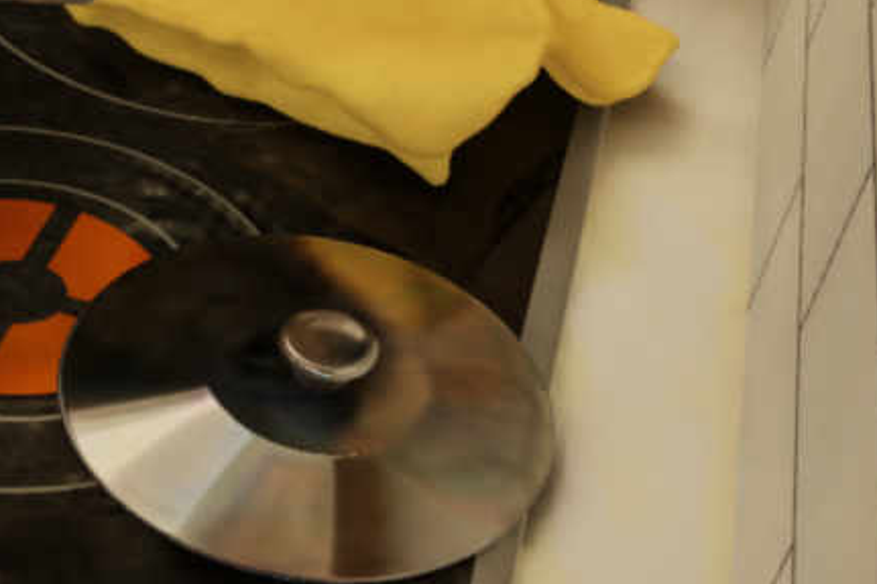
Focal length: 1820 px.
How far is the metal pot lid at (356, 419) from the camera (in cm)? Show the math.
Real span ≈ 8.2 cm
Opposite edges: (59, 360), (553, 458)
Span in the image = √((553 − 59)² + (458 − 360)²) = 504 px
Depth = focal length × real span / span in the image = 1820 × 8.2 / 504 = 29.6 cm
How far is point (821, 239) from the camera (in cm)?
31.7
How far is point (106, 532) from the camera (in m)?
0.27
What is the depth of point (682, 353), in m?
0.35
